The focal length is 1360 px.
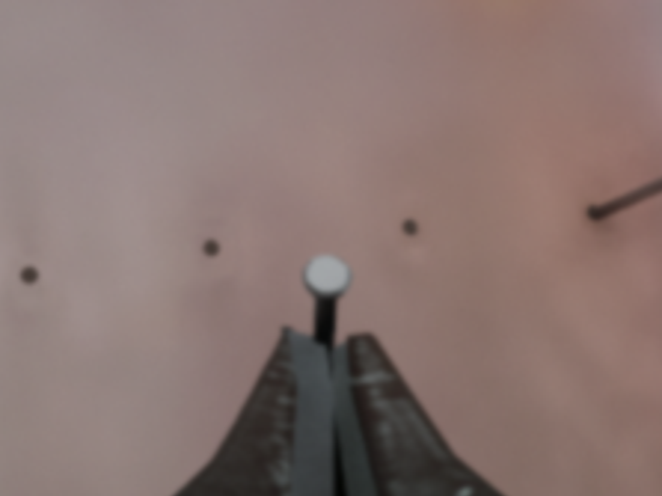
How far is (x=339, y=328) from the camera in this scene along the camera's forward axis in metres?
0.214

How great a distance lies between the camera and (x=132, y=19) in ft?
0.701

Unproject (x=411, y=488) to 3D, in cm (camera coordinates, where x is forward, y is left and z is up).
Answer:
(9.9, -0.6, -1.7)

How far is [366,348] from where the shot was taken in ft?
0.446

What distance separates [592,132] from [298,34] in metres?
0.054

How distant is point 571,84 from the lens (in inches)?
9.32

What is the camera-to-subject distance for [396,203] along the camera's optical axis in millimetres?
222

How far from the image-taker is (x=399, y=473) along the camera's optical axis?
0.102m

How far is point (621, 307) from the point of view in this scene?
0.757 feet

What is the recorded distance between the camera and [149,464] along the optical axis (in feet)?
0.658

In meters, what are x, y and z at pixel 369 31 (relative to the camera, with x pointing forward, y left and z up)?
(0.227, -0.006, 0.036)
